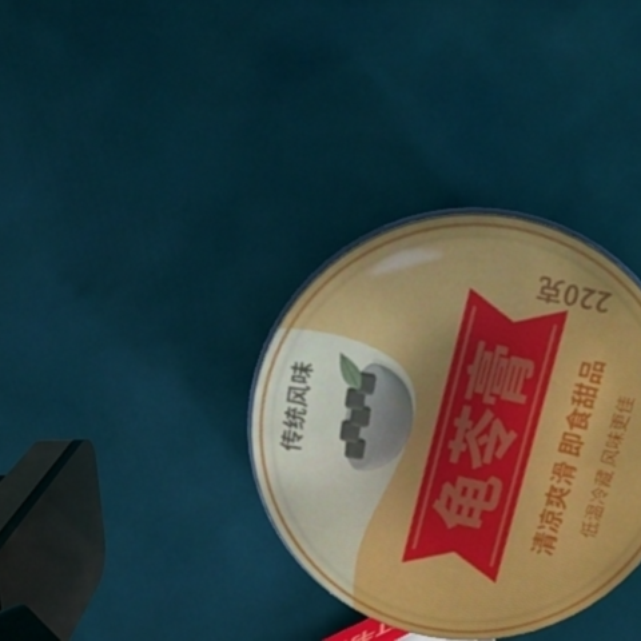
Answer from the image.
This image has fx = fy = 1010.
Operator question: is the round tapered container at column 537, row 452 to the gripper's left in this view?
no
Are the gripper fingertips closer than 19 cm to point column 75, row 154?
yes
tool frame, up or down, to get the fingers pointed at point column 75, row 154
It's up in the gripper's frame.
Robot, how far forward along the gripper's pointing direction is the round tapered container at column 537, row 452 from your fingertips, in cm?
Still 2.1 cm.
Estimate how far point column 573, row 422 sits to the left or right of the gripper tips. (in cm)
Close to 3.1 cm right.
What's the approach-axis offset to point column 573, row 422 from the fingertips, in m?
About 0.021 m, forward only.
